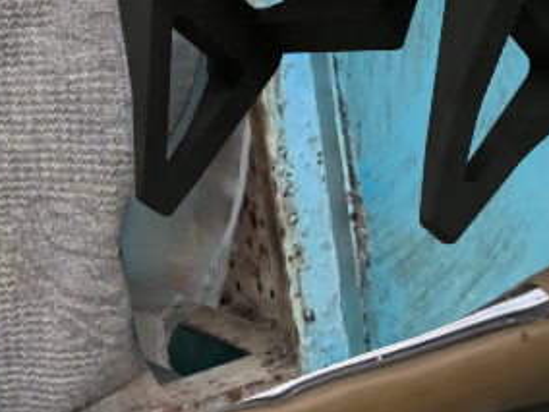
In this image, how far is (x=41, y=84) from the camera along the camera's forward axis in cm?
50.3

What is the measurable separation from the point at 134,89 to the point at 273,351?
11.17 inches

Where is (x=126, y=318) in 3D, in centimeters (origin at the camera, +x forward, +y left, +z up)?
(53.1, 6.8, -5.2)

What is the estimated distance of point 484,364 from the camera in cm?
31.1

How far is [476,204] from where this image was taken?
0.29m

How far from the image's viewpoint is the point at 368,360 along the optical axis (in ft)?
0.99

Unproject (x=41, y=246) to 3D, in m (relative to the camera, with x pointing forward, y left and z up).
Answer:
(0.524, 0.106, -0.018)

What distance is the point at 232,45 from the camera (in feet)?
1.24

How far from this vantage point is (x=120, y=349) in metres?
0.54

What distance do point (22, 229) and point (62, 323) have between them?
0.157ft

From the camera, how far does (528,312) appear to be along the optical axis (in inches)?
12.56

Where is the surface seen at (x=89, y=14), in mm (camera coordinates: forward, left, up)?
(493, 79, 82)

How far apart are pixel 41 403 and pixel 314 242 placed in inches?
6.10

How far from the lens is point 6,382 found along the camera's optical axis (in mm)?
546

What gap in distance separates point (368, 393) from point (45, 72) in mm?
261

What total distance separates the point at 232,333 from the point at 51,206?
16.6cm

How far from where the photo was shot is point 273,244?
1.926 feet

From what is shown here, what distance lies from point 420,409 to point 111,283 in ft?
0.79
